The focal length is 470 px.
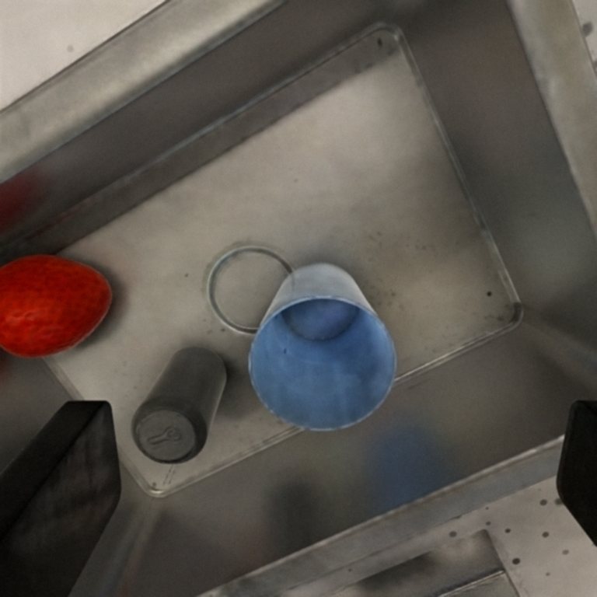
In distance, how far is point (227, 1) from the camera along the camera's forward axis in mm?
122

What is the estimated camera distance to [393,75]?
0.19 metres

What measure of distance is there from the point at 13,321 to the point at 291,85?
14.0 cm

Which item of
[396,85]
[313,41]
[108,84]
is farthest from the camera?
[396,85]

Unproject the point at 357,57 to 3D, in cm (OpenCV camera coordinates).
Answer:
(2.3, -9.5, 18.7)

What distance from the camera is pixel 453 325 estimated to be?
0.717 ft

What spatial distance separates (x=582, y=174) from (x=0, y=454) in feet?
0.74

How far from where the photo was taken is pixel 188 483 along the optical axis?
24.3 cm

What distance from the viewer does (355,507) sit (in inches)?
6.98

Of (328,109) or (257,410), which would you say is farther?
(257,410)

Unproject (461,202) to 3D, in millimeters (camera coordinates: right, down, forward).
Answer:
(70, -41, 203)

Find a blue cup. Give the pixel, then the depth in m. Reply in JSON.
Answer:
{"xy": [347, 359], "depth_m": 0.195}

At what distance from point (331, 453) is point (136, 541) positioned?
10.1 cm

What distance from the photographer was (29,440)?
19.8 cm

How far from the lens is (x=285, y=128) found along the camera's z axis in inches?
7.65

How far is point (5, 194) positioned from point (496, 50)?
0.503 ft

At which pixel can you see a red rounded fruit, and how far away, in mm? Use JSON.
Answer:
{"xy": [54, 311], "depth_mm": 181}

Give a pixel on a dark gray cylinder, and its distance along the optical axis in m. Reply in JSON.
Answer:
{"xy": [183, 400], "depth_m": 0.174}

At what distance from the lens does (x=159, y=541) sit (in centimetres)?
21.7

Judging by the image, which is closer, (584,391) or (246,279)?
(584,391)
